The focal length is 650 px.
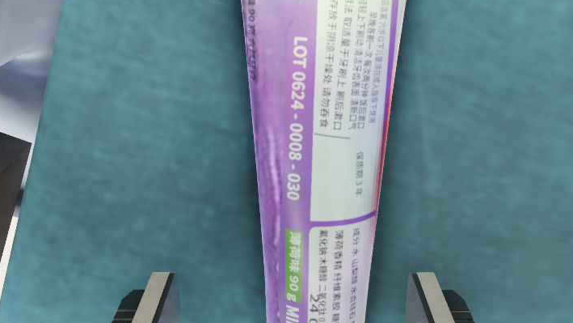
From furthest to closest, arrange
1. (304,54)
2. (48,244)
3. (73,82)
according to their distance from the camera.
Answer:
(48,244) → (73,82) → (304,54)

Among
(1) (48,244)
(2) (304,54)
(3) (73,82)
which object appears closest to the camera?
(2) (304,54)

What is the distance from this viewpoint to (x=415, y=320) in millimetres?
179

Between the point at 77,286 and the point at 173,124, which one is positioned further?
the point at 77,286

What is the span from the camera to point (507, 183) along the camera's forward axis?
0.703 feet

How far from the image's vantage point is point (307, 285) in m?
0.19

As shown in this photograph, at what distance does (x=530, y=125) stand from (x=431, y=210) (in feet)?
0.14

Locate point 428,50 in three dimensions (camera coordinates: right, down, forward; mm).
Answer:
(43, -34, 198)

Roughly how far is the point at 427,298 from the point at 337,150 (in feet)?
0.16

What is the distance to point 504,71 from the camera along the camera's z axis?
20.1 centimetres

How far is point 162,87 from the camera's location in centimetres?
20.3

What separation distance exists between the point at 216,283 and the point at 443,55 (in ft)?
0.36

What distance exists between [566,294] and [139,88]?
0.16 meters

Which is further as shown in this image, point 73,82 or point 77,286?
point 77,286

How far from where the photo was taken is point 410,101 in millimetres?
204

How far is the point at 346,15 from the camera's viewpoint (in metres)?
0.18

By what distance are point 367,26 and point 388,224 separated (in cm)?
7.1

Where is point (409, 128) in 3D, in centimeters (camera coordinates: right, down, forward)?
(3.9, -1.1, 20.7)

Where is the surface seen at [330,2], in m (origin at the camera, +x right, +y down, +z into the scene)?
(0.012, -0.044, 0.181)

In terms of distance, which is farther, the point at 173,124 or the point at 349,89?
the point at 173,124

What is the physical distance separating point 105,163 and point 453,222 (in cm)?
11.8

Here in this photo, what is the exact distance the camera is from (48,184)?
21.5 centimetres

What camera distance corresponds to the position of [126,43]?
0.648 feet
